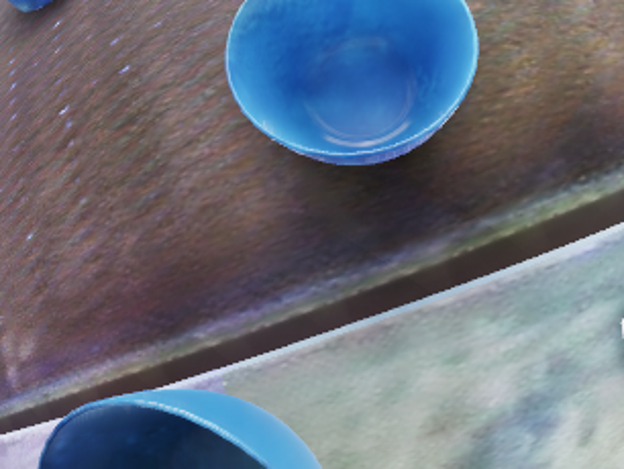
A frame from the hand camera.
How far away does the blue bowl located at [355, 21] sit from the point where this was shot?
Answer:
175 millimeters.
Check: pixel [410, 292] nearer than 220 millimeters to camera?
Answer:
Yes.
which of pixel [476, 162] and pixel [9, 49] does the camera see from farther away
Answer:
Pixel [9, 49].
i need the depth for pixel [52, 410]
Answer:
207 millimeters.
